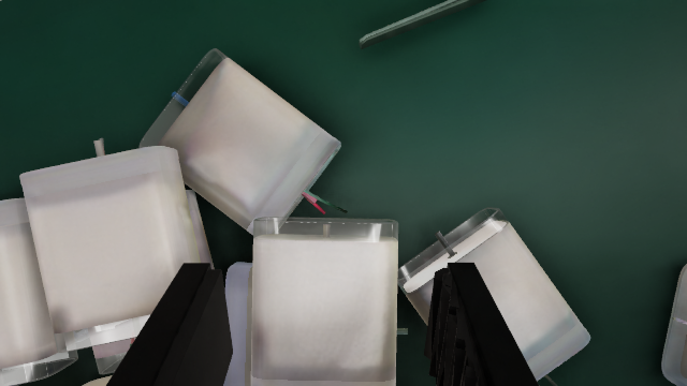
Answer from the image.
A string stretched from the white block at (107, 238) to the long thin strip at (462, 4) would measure 133 millimetres.
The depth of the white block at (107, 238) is 121 millimetres.
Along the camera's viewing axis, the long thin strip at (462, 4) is 151 millimetres out.
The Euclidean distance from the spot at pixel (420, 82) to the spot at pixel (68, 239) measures 120 millimetres.
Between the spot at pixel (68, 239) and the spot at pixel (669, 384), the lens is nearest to the spot at pixel (68, 239).
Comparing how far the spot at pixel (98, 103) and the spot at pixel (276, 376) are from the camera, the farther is the spot at pixel (98, 103).
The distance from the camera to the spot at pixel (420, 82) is 157 millimetres.
